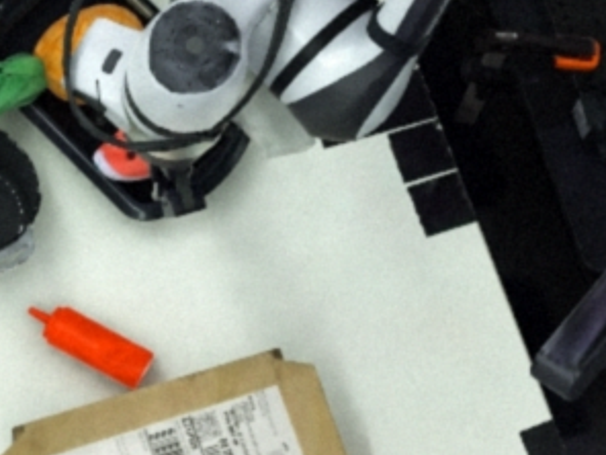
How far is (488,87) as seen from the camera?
117.60 inches

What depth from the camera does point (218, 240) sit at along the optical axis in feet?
9.385

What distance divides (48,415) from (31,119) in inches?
10.16

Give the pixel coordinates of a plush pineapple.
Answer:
(48, 56)

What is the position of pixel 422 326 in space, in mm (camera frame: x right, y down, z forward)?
(105, 87, 2857)

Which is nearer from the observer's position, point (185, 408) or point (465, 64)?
point (185, 408)

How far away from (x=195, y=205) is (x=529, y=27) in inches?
18.14

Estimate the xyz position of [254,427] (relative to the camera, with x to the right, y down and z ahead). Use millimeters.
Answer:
(-40, 165, 2698)

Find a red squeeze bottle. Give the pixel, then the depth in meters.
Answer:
(103, 347), 2.787 meters

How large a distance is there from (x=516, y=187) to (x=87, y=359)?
1.033 m

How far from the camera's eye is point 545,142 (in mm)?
2914

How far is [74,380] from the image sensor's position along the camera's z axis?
281.2 cm

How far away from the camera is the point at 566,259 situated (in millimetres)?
3642

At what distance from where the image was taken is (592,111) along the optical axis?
2.885m

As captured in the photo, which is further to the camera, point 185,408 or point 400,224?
point 400,224

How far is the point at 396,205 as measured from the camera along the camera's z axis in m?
2.886

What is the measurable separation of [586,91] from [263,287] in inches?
13.54

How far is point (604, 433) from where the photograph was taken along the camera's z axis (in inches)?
143.55
